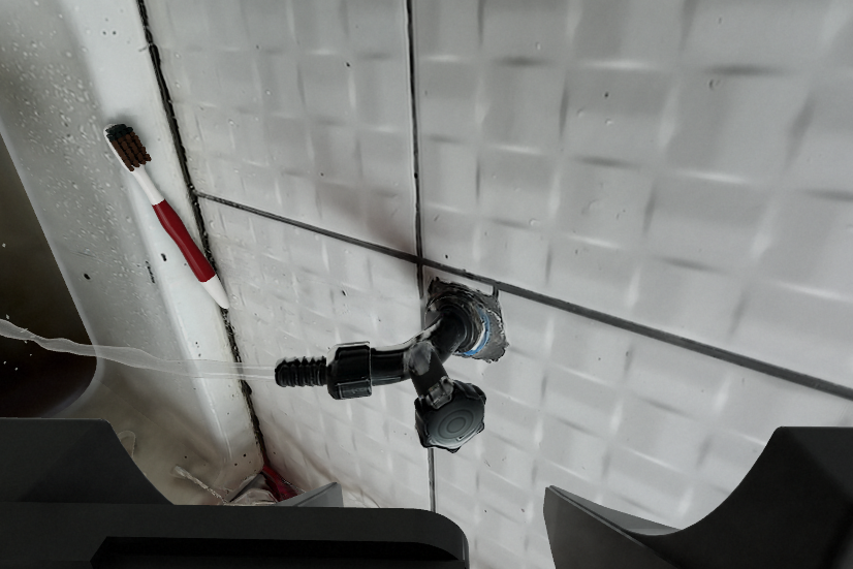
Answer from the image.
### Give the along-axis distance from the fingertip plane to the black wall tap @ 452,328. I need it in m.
Approx. 0.098 meters.

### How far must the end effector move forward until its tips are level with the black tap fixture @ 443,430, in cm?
Approx. 3.8 centimeters.

